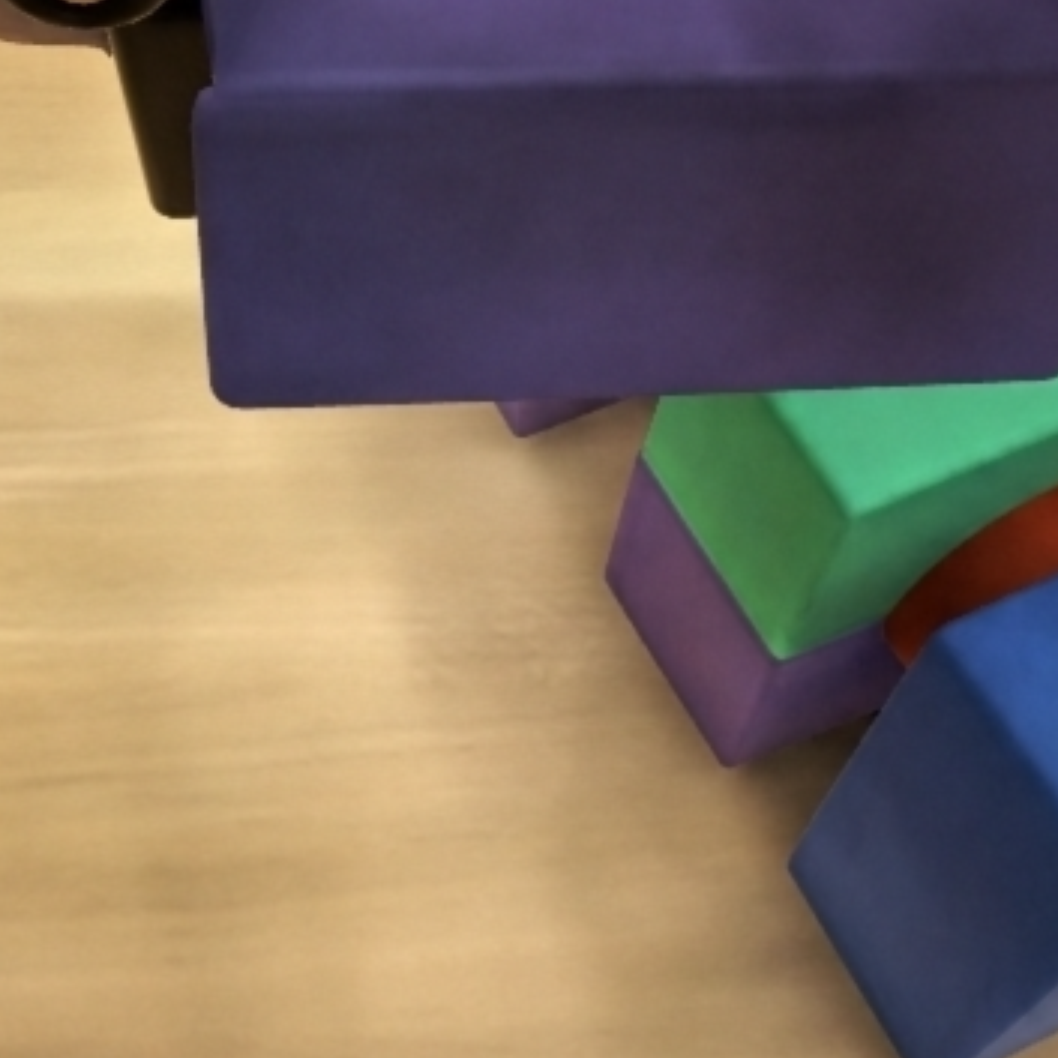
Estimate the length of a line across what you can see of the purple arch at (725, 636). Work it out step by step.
Physical size ≈ 4.4 cm
Edge pixels: (608, 554), (846, 722)
Size in the image = √((846 - 608)² + (722 - 554)²) = 291 px
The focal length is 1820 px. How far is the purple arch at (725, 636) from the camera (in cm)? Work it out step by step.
Depth = focal length · physical size / size in the image = 1820 · 4.4 / 291 = 27.5 cm
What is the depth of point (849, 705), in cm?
27.5
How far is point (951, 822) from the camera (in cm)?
21.5
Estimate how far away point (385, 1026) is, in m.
0.256
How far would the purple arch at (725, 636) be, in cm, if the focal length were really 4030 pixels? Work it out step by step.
Depth = focal length · physical size / size in the image = 4030 · 4.4 / 291 = 60.9 cm
